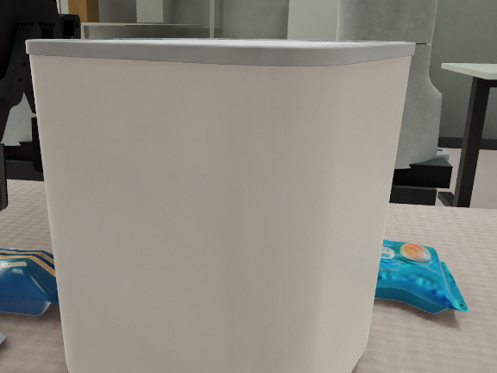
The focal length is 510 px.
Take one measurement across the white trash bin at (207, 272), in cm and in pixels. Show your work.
True size ≈ 15.3 cm
Edges: (47, 205), (388, 205)
Size in pixels = 388 - 47 = 341 px
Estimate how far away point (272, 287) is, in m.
0.173
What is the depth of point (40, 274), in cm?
31.2
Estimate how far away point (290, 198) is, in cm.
16.4
